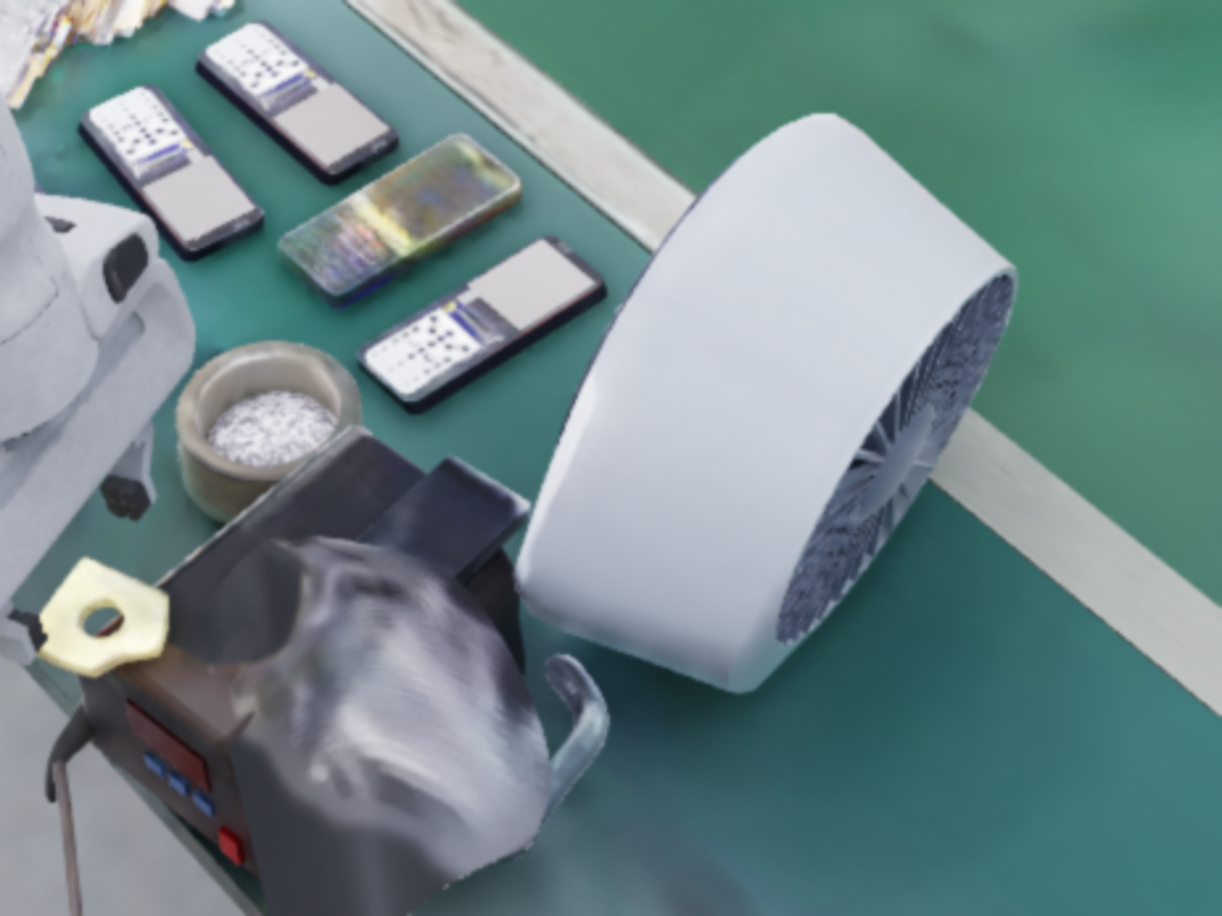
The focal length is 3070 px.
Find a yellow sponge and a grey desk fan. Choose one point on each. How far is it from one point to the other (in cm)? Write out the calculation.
Yellow sponge: pixel (143, 608), depth ≈ 134.5 cm
Grey desk fan: pixel (724, 378), depth ≈ 126.0 cm
Gap across the image ≈ 25.9 cm
Depth gap = 134.5 - 126.0 = 8.5 cm
Total distance = √(gap across the image² + depth gap²) = √(25.9² + 8.5²) = 27.3 cm
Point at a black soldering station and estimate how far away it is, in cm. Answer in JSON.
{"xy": [172, 698], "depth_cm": 132.4}
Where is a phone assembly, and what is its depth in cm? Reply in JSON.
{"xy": [463, 333], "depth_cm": 155.7}
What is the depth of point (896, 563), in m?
1.448
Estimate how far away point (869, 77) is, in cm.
166.3
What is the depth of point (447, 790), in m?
1.286
